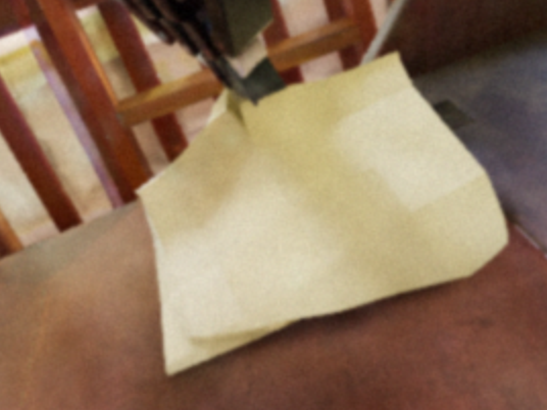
Operator: So how far away from us is pixel (x=235, y=223) in this picture?
[A] 0.160 m
[B] 0.339 m
Robot: B
Operator: Does the paper at (x=290, y=166) lie beyond 0.18 m of the camera?
[A] No
[B] Yes
Robot: B
Operator: What's the distance to pixel (x=423, y=247) from the camera position?
[A] 1.376 m
[B] 0.658 m
[C] 2.876 m
[D] 0.315 m
Robot: D
